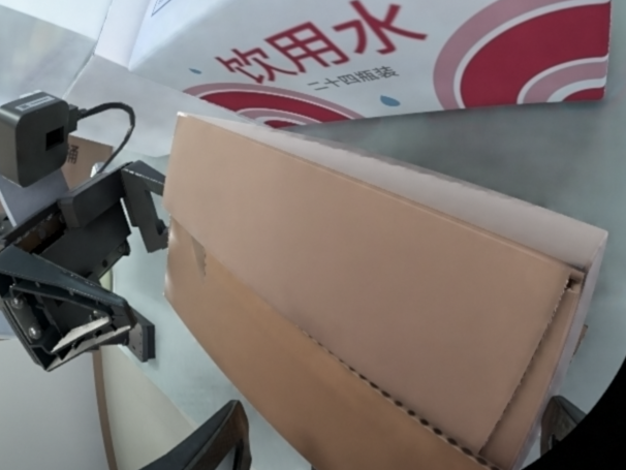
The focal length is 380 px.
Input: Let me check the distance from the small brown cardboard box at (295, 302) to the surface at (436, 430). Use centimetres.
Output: 6.1 cm
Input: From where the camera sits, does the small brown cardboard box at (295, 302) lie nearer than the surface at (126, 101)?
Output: yes
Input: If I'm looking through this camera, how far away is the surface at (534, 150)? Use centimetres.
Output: 22.6 cm
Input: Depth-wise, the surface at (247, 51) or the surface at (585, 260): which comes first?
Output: the surface at (585, 260)
